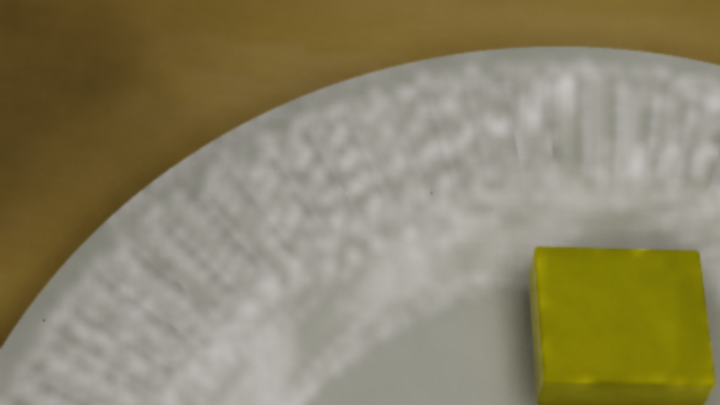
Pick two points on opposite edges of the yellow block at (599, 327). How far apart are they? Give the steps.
Physical span ≈ 3.2 cm
Opposite edges: (532, 326), (708, 329)
Span in the image = √((708 - 532)² + (329 - 326)²) = 176 px
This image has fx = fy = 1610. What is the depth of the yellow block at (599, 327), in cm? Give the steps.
Depth = focal length · physical span / span in the image = 1610 · 3.2 / 176 = 29.3 cm
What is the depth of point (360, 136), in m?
0.30
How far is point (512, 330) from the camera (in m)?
0.30
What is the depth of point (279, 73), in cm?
32.7
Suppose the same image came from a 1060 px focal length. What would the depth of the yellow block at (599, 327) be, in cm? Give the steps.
Depth = focal length · physical span / span in the image = 1060 · 3.2 / 176 = 19.3 cm
